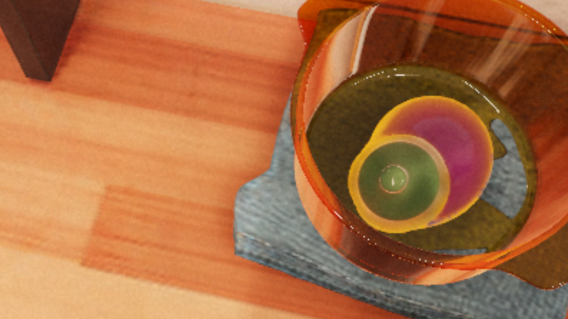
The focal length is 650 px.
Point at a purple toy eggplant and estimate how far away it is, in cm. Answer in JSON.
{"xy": [449, 165], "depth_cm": 16.3}
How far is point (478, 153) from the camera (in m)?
0.170
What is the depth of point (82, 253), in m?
0.214
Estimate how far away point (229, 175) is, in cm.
22.1
